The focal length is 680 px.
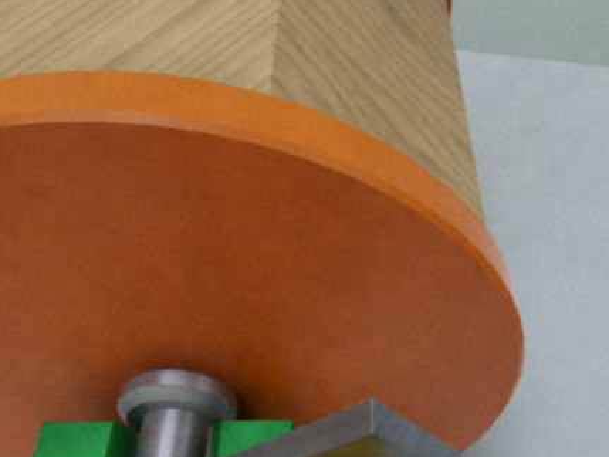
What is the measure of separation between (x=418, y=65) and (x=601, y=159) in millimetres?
188

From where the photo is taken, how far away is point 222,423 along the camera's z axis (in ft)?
0.383

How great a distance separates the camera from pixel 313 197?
3.61 inches

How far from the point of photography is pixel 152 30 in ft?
0.376

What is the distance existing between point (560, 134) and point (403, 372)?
0.765 ft

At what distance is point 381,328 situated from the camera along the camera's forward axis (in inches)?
4.45

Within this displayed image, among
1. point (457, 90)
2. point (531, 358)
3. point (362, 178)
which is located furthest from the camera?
point (531, 358)

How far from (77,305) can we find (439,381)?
65 millimetres

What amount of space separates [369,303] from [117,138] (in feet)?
0.151

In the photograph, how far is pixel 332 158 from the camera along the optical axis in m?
0.088

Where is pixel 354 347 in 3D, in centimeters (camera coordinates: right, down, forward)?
(0.9, 2.1, 11.7)

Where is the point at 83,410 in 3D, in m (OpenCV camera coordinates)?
(-0.045, 0.037, 0.138)

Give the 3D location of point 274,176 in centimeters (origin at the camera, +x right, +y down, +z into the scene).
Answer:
(-0.4, -0.7, 8.9)

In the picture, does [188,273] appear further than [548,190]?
No

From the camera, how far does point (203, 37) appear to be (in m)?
0.110

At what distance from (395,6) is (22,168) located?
0.101 m

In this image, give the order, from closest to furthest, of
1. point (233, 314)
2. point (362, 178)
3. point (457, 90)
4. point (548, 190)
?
point (362, 178) → point (233, 314) → point (457, 90) → point (548, 190)

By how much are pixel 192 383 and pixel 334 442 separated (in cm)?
4.6

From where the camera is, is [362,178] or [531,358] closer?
[362,178]

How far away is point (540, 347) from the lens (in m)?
0.240

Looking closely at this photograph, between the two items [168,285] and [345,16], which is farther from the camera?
[345,16]

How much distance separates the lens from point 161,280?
0.347ft

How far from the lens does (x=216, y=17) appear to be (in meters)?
0.113
